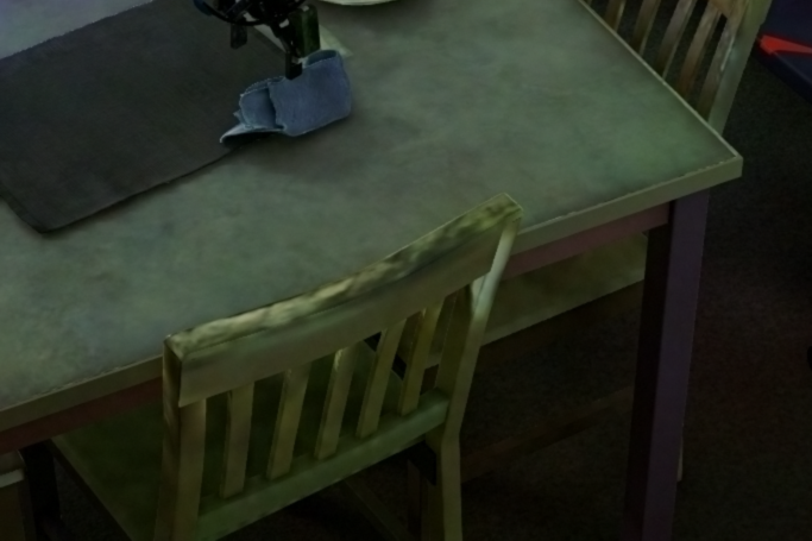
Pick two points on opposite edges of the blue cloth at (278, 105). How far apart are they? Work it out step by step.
Real span ≈ 14.6 cm
Opposite edges: (240, 121), (348, 78)
Apparent span = √((348 − 240)² + (121 − 78)²) = 116 px
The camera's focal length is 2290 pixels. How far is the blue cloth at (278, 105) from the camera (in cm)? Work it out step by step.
Distance = focal length × real span ÷ apparent span = 2290 × 14.6 ÷ 116 = 288.2 cm
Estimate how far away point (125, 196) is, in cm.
266.9
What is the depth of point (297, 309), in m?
2.345
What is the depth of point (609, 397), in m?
3.222
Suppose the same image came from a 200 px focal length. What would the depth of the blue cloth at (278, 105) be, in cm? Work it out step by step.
Distance = focal length × real span ÷ apparent span = 200 × 14.6 ÷ 116 = 25.2 cm
